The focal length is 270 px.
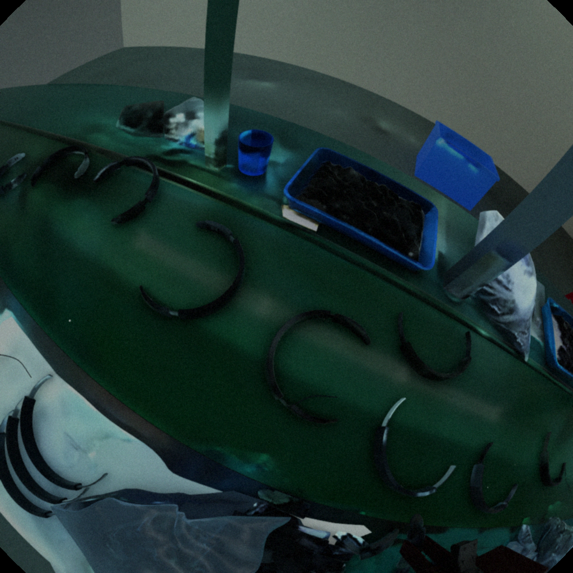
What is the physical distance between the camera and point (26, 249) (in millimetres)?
378

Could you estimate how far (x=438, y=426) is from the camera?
0.37 m

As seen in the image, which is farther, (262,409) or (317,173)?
(317,173)

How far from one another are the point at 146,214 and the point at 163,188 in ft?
0.25

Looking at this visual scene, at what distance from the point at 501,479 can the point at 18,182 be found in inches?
55.63

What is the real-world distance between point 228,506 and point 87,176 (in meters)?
0.74

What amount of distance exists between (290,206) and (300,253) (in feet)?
0.34

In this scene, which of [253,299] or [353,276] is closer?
[253,299]

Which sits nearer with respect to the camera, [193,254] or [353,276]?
[193,254]

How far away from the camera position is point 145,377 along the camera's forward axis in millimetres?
336

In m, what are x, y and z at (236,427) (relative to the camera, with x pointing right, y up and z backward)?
(-0.069, -0.195, -0.330)

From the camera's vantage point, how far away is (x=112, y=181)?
49.5 centimetres

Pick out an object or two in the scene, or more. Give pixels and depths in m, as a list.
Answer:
- curved black headphone headband (311,315): 0.401 m

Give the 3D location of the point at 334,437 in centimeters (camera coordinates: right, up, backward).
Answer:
(7.1, -22.1, -34.4)

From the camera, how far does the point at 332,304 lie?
445 mm

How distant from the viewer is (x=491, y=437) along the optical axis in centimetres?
36.6

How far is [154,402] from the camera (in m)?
0.32

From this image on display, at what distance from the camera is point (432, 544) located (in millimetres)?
185
